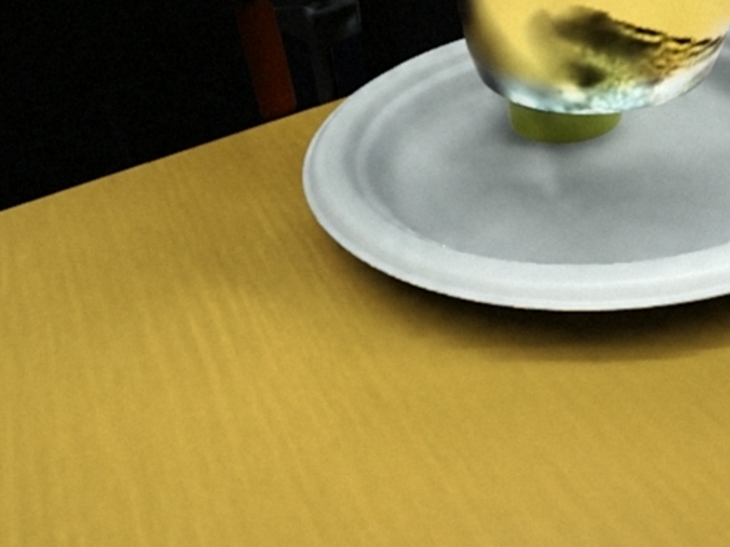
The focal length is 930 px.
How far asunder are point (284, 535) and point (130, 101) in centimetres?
121.4

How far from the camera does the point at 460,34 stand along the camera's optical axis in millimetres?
587

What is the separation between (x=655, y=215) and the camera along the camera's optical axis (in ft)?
0.873

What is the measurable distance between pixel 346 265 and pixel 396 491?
88 mm

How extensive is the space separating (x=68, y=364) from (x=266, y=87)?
0.270 m

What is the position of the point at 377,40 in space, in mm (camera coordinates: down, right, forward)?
(-146, 8, 576)

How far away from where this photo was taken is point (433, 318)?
248mm

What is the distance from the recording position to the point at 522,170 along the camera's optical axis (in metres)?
0.297

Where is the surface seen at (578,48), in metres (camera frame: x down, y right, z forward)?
(-0.049, 0.046, 0.202)

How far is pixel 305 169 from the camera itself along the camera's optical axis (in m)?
0.292

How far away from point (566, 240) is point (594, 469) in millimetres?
82

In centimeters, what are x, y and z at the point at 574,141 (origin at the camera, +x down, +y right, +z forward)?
(-4.3, 6.8, 30.3)

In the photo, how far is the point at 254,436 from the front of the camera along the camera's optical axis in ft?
0.731

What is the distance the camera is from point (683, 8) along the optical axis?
0.197 m

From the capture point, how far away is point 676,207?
0.267 m

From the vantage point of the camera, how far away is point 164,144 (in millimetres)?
1388
